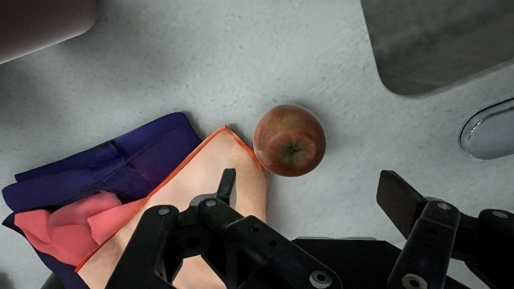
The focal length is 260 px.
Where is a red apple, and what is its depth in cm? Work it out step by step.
Position in the image: (288, 137)
Edges: (253, 140), (326, 140)
Size in pixels = 326 - 253 = 73 px
Real size ≈ 6.1 cm
Depth = focal length · real size / size in pixels = 260 · 6.1 / 73 = 21.7 cm
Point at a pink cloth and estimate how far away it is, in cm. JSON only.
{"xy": [71, 240], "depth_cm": 28.4}
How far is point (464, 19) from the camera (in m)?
0.345
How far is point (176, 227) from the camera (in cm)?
10.5
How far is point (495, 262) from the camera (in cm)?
10.6
